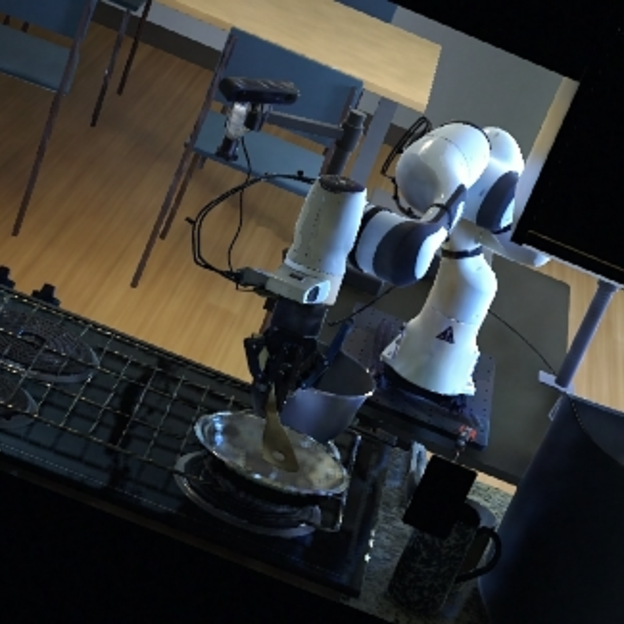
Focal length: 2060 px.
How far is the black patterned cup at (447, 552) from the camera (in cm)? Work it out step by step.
Physical size ≈ 16.7 cm
Edge pixels: (391, 597), (481, 526)
Size in the image = √((481 - 391)² + (597 - 526)²) = 115 px
Distance = focal length · physical size / size in the image = 2060 · 16.7 / 115 = 299.1 cm
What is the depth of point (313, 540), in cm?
303.6
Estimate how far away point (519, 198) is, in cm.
284.1
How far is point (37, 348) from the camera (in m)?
3.231
